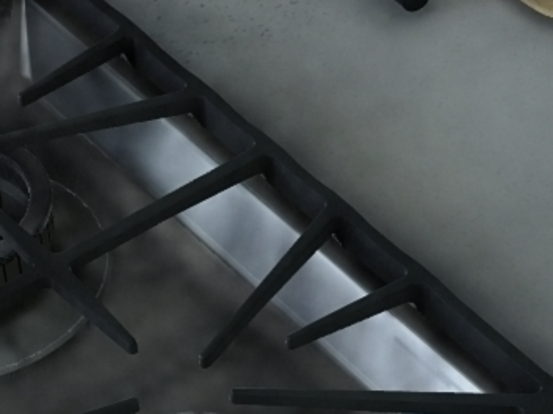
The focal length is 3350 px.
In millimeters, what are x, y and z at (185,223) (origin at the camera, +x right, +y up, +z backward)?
(-50, -9, -1850)

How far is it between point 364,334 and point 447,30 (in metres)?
0.242

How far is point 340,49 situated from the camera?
191.0cm

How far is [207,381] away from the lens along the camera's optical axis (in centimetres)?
176.9

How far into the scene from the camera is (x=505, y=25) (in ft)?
6.283

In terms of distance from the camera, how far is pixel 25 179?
1833mm

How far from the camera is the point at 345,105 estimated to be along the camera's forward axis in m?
1.874

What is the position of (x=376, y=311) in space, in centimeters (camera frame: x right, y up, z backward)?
(5.1, -5.3, -169.6)

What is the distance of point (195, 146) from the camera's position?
6.051 ft

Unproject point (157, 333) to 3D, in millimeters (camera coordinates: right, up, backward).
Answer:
(-64, -68, -1799)

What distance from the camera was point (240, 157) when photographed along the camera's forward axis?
1779 millimetres

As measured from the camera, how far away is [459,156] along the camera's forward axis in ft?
6.023

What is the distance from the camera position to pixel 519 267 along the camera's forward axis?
176.8 cm
